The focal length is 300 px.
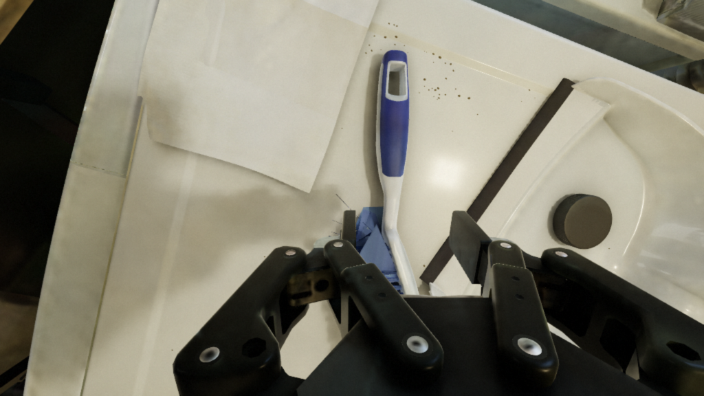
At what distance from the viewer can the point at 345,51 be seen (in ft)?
0.785

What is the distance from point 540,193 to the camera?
28.2cm

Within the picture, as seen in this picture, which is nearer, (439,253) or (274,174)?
(274,174)

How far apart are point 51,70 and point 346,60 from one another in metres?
1.457

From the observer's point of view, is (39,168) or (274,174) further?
(39,168)

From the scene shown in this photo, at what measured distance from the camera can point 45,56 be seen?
43.18 inches

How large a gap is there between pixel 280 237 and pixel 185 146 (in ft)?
0.344

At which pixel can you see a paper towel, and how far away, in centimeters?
(273, 37), 23.6 centimeters

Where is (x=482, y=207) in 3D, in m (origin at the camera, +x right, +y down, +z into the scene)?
(0.119, 0.009, 0.272)

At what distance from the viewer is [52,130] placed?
1041 mm

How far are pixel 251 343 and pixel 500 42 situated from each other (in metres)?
0.296

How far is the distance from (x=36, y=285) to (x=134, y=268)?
1.477m

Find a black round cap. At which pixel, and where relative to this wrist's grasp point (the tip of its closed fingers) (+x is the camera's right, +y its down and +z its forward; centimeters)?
(570, 218), offset (17.3, 0.4, 10.5)

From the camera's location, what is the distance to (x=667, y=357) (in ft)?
0.230

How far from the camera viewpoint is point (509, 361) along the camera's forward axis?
0.216ft

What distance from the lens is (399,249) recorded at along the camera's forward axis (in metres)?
0.243

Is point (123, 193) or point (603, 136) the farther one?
point (603, 136)

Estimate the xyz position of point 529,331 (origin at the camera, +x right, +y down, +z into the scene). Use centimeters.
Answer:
(4.3, 3.2, 7.1)

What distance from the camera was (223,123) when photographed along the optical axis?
23.6 cm
